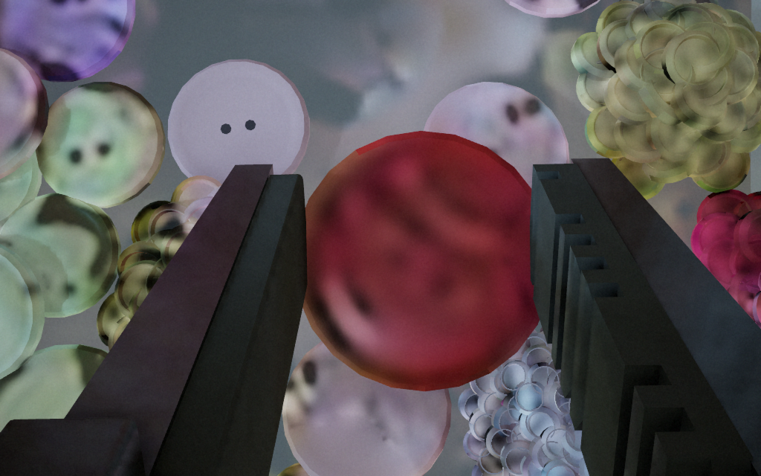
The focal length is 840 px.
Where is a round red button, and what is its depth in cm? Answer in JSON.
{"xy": [406, 234], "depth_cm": 8.2}
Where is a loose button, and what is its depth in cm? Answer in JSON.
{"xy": [126, 133], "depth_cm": 13.6}
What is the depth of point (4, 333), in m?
0.130
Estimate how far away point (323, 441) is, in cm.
12.5
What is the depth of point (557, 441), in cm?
12.0
